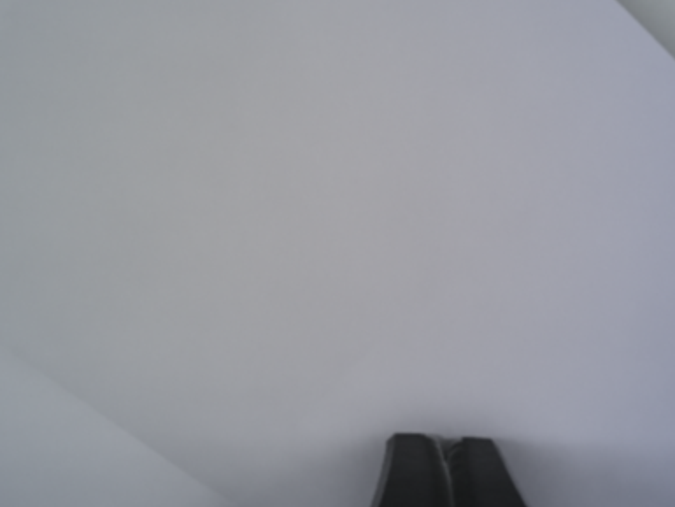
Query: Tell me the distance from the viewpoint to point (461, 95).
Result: 0.094m
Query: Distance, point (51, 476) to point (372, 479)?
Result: 0.039m
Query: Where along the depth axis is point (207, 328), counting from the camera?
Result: 0.106m
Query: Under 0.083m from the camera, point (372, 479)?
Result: No
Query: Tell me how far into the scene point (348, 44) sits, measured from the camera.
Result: 0.093m
